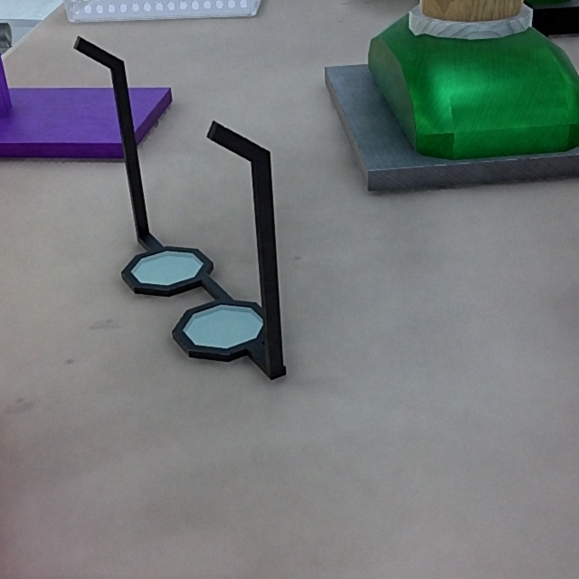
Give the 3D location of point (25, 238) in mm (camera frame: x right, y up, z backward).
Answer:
(-138, 27, -438)

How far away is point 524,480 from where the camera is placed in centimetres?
27.1

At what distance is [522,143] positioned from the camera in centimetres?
46.1

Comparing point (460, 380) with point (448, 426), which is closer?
point (448, 426)

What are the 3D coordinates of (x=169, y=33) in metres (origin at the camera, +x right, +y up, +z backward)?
(-0.114, 0.244, -0.798)

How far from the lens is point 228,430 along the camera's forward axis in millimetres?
299

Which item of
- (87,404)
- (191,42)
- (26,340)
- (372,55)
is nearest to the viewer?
(87,404)

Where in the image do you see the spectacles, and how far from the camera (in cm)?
[253, 330], 34.6 cm

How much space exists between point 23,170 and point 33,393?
23.6 centimetres

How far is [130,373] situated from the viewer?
13.04 inches

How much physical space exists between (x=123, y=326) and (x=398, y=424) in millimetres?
131

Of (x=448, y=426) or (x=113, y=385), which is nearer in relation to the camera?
(x=448, y=426)

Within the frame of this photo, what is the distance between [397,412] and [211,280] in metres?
0.119

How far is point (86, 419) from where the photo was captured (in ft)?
1.011

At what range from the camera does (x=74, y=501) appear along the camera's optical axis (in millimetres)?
272

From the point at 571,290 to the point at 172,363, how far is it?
176mm

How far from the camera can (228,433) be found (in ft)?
0.976

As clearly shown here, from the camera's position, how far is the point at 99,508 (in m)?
0.269
